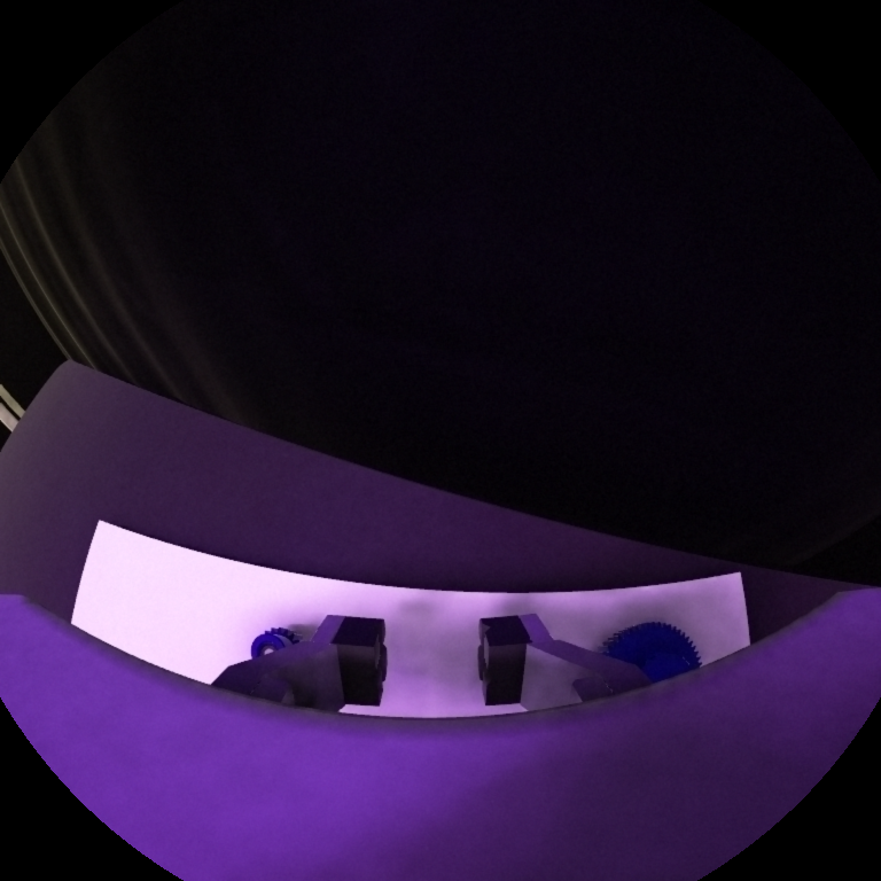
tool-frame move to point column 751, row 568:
Right 19.1 cm; down 2.2 cm; forward 5.7 cm.
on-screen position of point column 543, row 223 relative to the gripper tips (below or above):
Above.
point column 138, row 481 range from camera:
16.8 cm.
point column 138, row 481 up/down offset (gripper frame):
Up 2.9 cm.
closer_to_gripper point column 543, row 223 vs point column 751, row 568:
Point column 751, row 568.
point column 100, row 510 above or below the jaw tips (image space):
Above.
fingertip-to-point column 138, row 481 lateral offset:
Left 19.3 cm.
